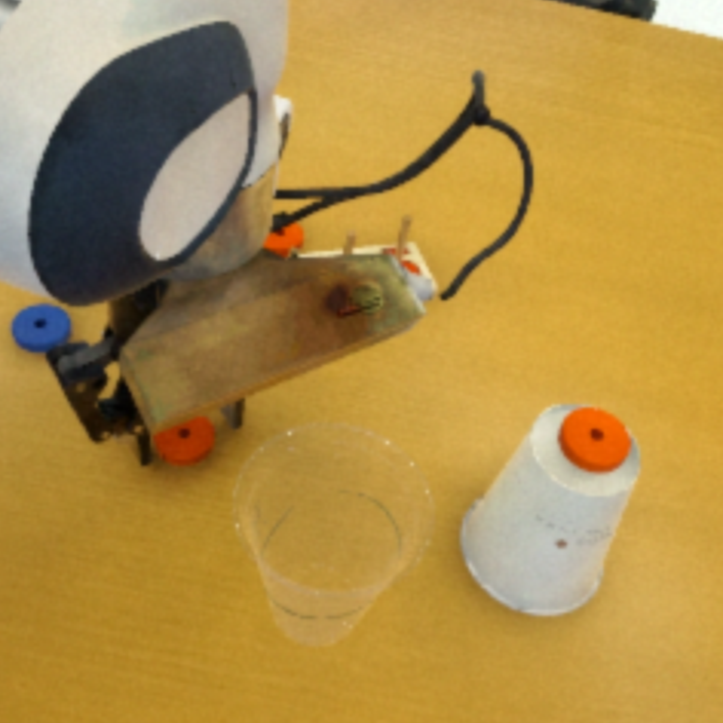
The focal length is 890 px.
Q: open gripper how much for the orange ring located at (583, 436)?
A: 3.7cm
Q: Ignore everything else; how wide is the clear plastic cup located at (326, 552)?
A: 9.2cm
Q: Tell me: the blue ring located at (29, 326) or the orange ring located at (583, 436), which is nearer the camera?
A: the orange ring
